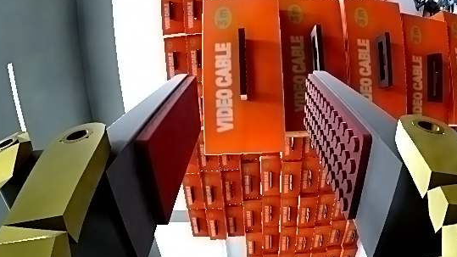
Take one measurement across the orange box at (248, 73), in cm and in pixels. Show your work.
Physical size ≈ 4.5 cm
Edges: (202, 75), (282, 72)
Apparent size = √((282 − 202)² + (75 − 72)²) = 80 px
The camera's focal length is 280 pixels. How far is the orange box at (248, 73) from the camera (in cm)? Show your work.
Distance from the camera = focal length × physical size / apparent size = 280 × 4.5 / 80 = 15.8 cm
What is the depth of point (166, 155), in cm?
6.2
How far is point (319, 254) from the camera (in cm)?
79.3
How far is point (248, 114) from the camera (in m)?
0.156
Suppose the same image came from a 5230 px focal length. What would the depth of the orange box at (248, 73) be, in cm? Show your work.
Distance from the camera = focal length × physical size / apparent size = 5230 × 4.5 / 80 = 294.2 cm
